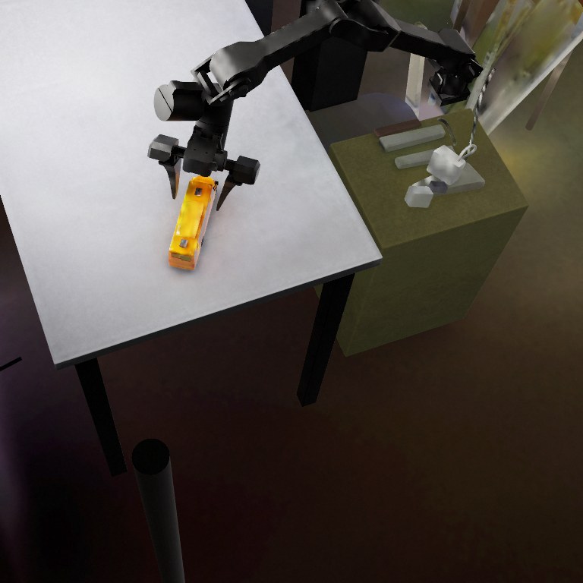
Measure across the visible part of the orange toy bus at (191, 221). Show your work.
Real size ≈ 5.3 cm
Endpoints: (178, 218), (206, 226)
Size in the image = √((206 − 178)² + (226 − 218)²) = 29 px
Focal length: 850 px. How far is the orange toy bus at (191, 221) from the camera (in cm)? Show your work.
Depth = focal length × real size / size in the image = 850 × 5.3 / 29 = 155.3 cm
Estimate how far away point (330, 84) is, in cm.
227.4
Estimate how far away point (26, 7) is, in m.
1.74
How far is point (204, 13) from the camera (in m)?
1.78
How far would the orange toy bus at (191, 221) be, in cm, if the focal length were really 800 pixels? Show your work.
Depth = focal length × real size / size in the image = 800 × 5.3 / 29 = 146.2 cm
